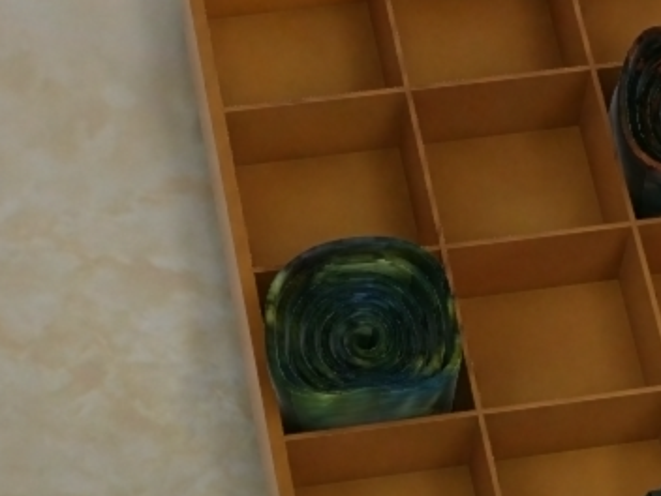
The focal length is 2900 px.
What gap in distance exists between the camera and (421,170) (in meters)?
1.294

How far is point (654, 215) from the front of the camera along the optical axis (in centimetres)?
129.0

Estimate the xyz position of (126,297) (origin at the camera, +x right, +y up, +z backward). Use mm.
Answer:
(-91, -22, -1307)

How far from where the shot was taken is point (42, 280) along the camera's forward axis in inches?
51.55

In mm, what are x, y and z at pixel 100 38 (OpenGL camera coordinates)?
(-109, 99, -1381)

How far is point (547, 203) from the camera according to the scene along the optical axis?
1339 millimetres

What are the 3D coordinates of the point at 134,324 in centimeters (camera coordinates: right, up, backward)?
(-8.8, -3.4, -130.0)

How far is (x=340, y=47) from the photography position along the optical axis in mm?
1380

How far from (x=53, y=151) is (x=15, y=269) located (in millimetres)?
66

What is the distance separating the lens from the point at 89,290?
1308mm

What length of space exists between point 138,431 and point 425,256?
0.149 m

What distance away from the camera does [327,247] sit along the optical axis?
4.076ft

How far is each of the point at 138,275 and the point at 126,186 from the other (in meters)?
0.048

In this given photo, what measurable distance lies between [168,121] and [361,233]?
109mm

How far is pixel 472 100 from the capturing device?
4.360ft

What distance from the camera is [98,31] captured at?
1383 mm

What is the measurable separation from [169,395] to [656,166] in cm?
23.6
